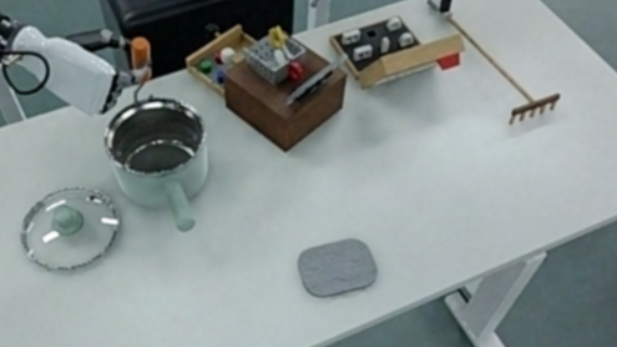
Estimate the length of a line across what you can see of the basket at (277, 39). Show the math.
Real size ≈ 8.2 cm
Opposite edges: (261, 76), (292, 40)
Size in pixels = √((292 − 261)² + (76 − 40)²) = 48 px
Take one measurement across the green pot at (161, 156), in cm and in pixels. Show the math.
Real size ≈ 14.9 cm
Opposite edges: (112, 164), (206, 164)
Size in pixels = 206 − 112 = 94 px
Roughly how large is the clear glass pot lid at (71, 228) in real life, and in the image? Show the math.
Real size ≈ 15.4 cm
Opposite edges: (21, 228), (118, 228)
Size in pixels = 118 − 21 = 97 px
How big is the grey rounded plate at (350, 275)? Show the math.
Real size ≈ 11.7 cm
Opposite edges: (300, 277), (373, 258)
Size in pixels = √((373 − 300)² + (277 − 258)²) = 75 px
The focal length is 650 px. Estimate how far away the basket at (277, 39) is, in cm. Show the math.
Distance from the camera = focal length × real size / size in pixels = 650 × 8.2 / 48 = 111.0 cm
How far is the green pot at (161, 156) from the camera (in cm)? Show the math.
Distance from the camera = focal length × real size / size in pixels = 650 × 14.9 / 94 = 103.0 cm
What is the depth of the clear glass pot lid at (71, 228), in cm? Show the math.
Distance from the camera = focal length × real size / size in pixels = 650 × 15.4 / 97 = 103.2 cm
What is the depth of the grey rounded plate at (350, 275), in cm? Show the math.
Distance from the camera = focal length × real size / size in pixels = 650 × 11.7 / 75 = 101.4 cm
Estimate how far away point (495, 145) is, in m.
1.118
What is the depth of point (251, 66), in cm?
111.1
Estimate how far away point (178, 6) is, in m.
1.339
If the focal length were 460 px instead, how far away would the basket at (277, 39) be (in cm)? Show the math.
Distance from the camera = focal length × real size / size in pixels = 460 × 8.2 / 48 = 78.6 cm
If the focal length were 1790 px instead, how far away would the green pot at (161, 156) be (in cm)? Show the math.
Distance from the camera = focal length × real size / size in pixels = 1790 × 14.9 / 94 = 283.7 cm
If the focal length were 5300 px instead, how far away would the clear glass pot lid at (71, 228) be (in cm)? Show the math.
Distance from the camera = focal length × real size / size in pixels = 5300 × 15.4 / 97 = 841.4 cm
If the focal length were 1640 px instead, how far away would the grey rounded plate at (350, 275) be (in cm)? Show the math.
Distance from the camera = focal length × real size / size in pixels = 1640 × 11.7 / 75 = 255.8 cm
